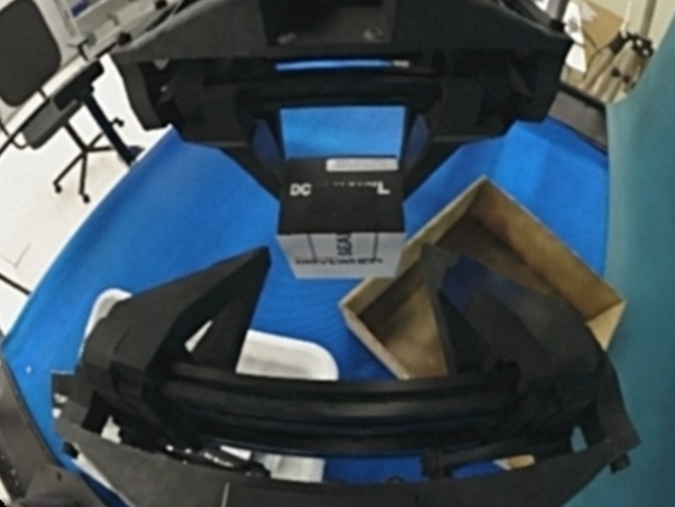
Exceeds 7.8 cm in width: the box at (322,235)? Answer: No
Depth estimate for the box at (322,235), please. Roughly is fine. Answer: The distance from the camera to the box at (322,235) comes out to 14 cm.
